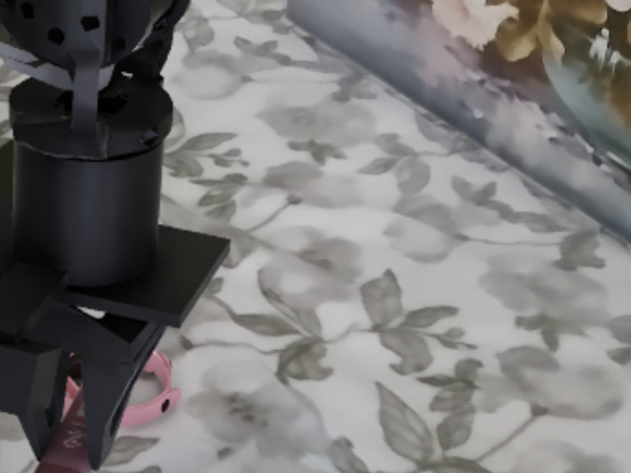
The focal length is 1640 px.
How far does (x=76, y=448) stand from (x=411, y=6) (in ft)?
1.56

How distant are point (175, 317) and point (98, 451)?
3.72 inches

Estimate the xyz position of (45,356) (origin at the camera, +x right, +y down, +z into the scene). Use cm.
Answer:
(-9.4, 4.1, 58.0)

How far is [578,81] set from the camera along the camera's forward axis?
0.98 metres

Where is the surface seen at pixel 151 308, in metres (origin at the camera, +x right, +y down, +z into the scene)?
(-0.062, 0.027, 0.630)

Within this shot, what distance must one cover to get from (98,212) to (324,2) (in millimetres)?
548

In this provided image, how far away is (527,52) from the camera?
1010 mm

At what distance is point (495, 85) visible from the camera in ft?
3.40

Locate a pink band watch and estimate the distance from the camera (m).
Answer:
(159, 359), 0.864 m

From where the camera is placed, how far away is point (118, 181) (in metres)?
0.62

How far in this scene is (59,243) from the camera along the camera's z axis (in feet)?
2.07

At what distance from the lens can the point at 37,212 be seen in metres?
0.63

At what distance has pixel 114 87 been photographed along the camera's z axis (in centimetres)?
65.7

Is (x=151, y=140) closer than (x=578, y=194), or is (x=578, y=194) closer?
(x=151, y=140)

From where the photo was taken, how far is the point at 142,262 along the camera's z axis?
65.0cm

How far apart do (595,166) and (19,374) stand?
506 mm
